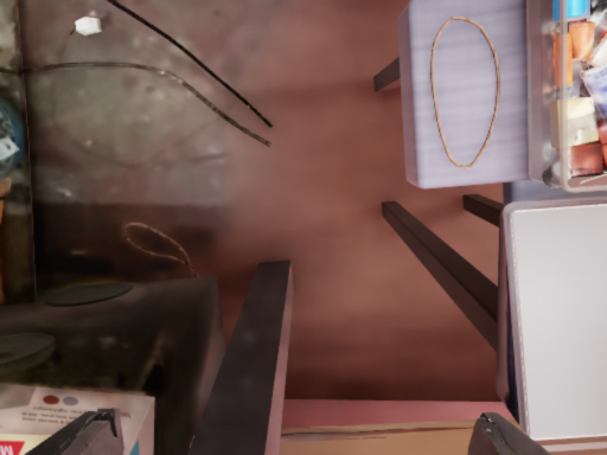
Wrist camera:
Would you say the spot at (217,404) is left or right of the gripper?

Left.

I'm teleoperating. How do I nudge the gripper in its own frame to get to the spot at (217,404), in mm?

Left 76 millimeters / down 273 millimeters / forward 298 millimeters.

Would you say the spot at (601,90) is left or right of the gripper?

Right.

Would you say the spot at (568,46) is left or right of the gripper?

Right.

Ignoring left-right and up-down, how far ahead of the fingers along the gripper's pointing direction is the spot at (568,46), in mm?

180 millimeters.

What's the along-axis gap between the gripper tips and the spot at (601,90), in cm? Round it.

17 centimeters.

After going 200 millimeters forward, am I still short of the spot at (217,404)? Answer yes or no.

Yes.

